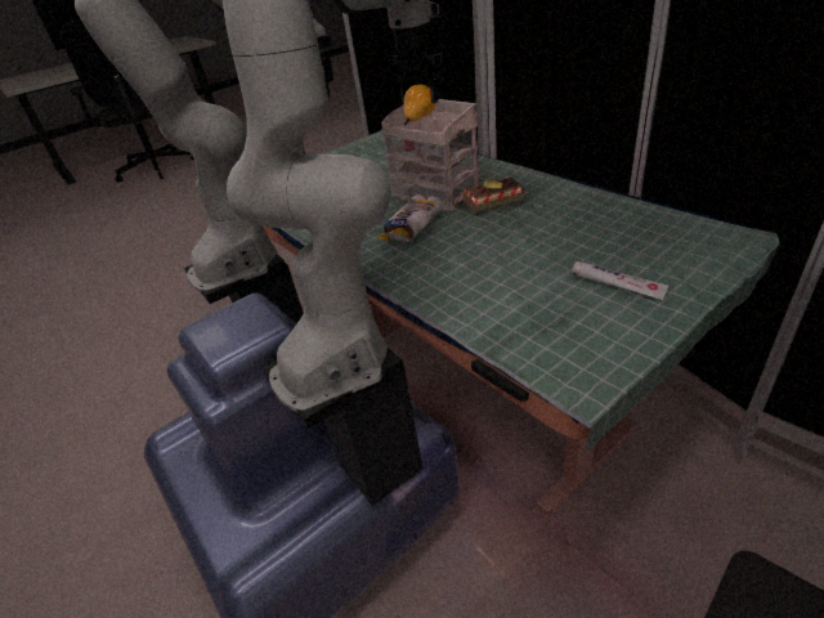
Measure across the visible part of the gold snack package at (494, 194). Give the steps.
Actual size ≈ 16.5 cm
Edge pixels: (463, 202), (523, 187)
Size in the image = sqrt((523 - 463)^2 + (202 - 187)^2) = 62 px
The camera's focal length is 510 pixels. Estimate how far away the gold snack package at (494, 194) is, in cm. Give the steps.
Distance = focal length * actual size / size in the image = 510 * 16.5 / 62 = 135.7 cm
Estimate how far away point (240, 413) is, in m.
1.018
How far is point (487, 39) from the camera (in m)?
1.577
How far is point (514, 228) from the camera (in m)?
1.301
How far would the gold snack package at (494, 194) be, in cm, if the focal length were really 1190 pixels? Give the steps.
Distance = focal length * actual size / size in the image = 1190 * 16.5 / 62 = 316.7 cm
